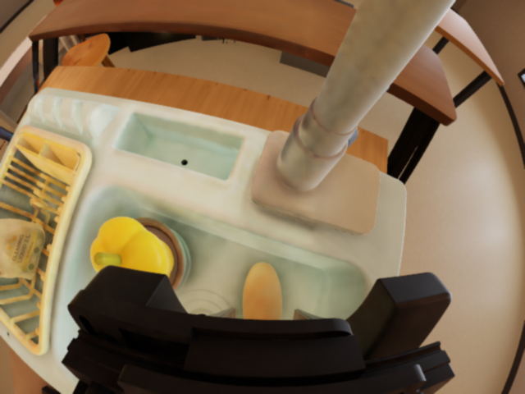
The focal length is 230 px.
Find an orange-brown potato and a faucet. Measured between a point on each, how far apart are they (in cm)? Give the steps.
Orange-brown potato: at (257, 307), depth ≈ 15.0 cm
Faucet: at (396, 26), depth ≈ 3.4 cm
Offset in the image plane ≈ 12.2 cm
Depth offset = 15.0 - 3.4 = 11.6 cm
Straight-line distance = √(offset in the image plane² + depth offset²) = √(12.2² + 11.6²) = 16.8 cm
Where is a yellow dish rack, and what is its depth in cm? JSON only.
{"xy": [52, 153], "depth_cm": 13.9}
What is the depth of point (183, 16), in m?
0.169
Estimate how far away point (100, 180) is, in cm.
13.2
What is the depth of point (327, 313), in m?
0.166
